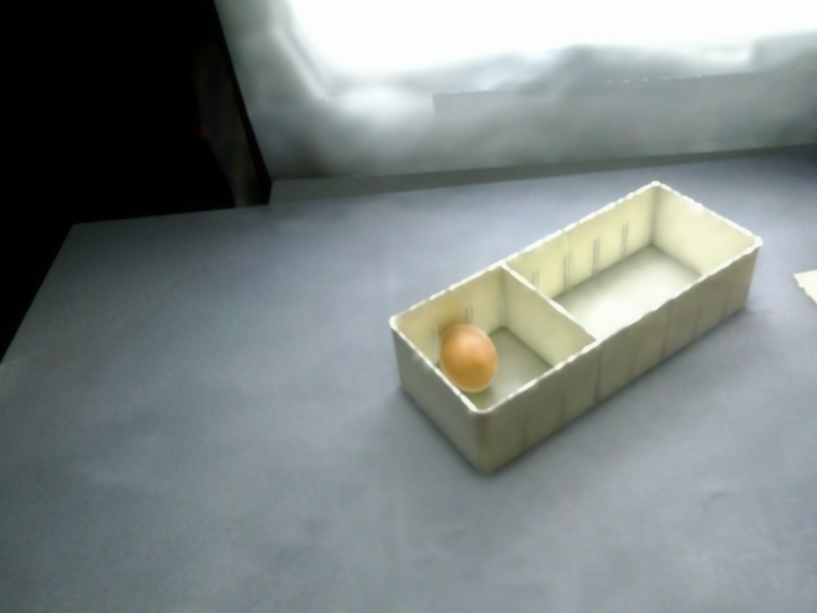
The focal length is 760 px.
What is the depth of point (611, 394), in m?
0.588
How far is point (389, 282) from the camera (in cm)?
70.7
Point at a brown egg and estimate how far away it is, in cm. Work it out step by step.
Location: (471, 347)
Opposite edges: (467, 325), (467, 390)
Size in the image = 390 − 325 = 65 px
Actual size ≈ 5.1 cm
Depth = focal length × actual size ÷ size in the image = 760 × 5.1 ÷ 65 = 59.6 cm
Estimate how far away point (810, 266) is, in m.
0.691
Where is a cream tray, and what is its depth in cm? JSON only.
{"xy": [630, 257], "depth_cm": 71.1}
